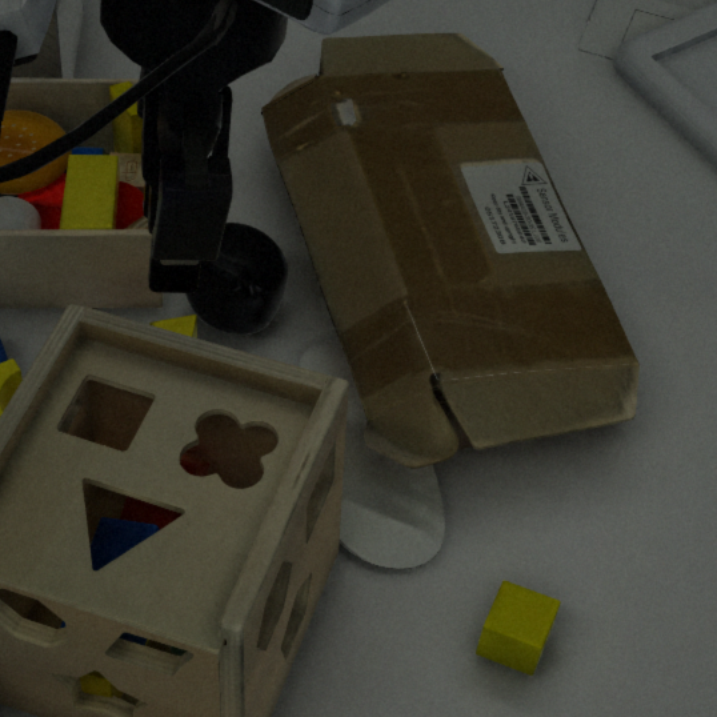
depth separation the brown cardboard package near (472, 357) to the surface at (492, 5) (millimeters)	283
the wooden shape sorter box near (100, 383) depth (from camera) (millimeters)	811
viewer distance to the surface at (552, 661) (millimeters)	837
range to the surface at (104, 541) (millimeters)	777
farther of the surface at (457, 569) and the surface at (152, 597)	surface at (457, 569)
front-most of the surface at (617, 84), the surface at (11, 492)	surface at (11, 492)
3D dist the brown cardboard package near (472, 357) to the wooden shape sorter box near (100, 383) (millimeters)	197
